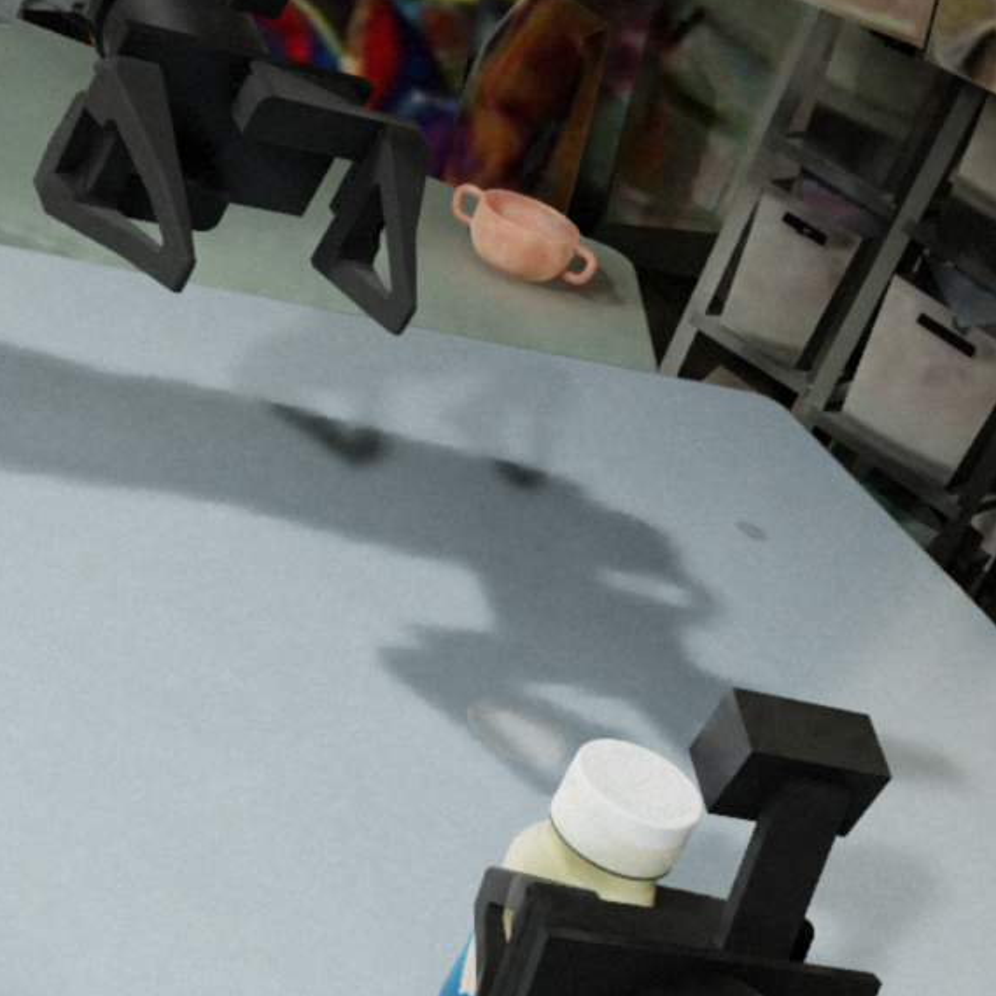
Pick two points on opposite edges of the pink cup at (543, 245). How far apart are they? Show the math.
True size ≈ 15.9 cm
Opposite edges: (451, 209), (596, 267)
Size in the image = √((596 - 451)² + (267 - 209)²) = 156 px
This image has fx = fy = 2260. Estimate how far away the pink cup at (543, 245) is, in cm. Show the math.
Depth = focal length × true size / size in the image = 2260 × 15.9 / 156 = 230.3 cm
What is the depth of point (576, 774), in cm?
64.3
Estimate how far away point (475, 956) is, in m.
0.677
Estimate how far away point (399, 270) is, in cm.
83.0
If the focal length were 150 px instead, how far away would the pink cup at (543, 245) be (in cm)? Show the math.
Depth = focal length × true size / size in the image = 150 × 15.9 / 156 = 15.3 cm
